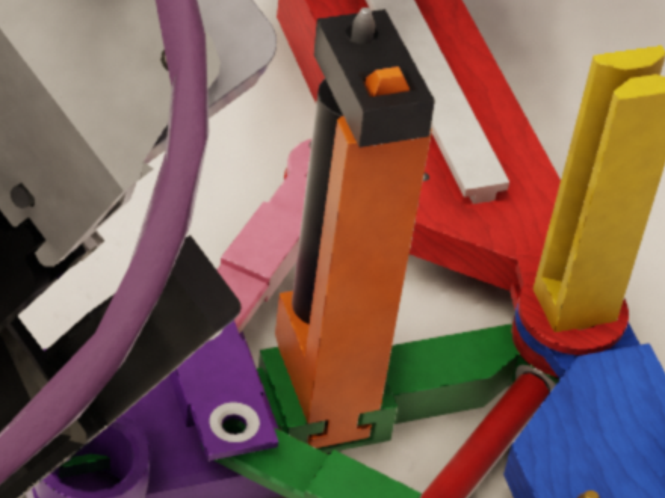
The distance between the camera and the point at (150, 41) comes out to 39.7 cm.
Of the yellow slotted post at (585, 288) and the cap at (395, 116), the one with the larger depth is the yellow slotted post.
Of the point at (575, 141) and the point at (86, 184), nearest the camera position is the point at (86, 184).
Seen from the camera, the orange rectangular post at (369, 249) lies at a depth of 56.4 cm.
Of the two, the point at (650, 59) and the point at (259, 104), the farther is the point at (259, 104).
